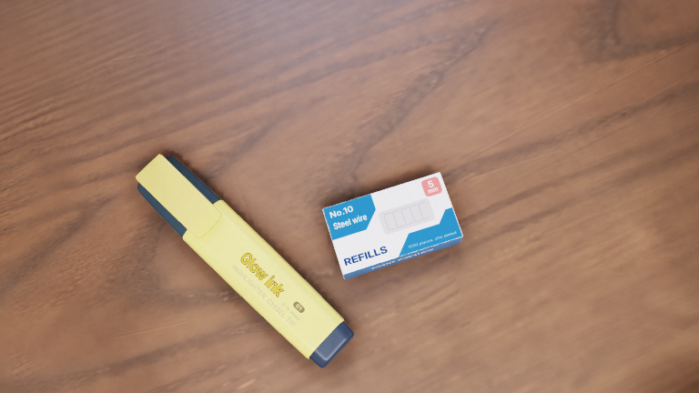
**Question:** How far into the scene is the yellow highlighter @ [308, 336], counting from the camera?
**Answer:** 29.8 cm

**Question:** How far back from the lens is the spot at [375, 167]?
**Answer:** 33.0 cm

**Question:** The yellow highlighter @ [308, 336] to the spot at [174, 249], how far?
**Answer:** 7.4 cm

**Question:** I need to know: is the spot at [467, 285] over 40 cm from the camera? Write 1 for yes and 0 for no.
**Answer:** 0

